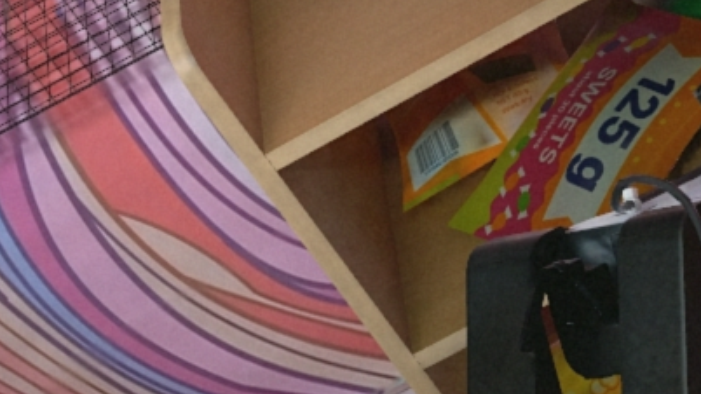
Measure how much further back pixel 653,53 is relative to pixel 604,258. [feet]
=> Roughly 1.7 ft.
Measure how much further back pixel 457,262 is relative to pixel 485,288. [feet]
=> Roughly 1.7 ft.
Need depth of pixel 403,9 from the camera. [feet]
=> It's about 4.8 ft away.
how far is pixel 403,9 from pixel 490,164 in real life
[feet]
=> Approximately 0.5 ft.
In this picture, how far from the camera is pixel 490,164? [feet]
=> I'd say 5.3 ft.
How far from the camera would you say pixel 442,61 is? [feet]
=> Looks like 4.7 ft.
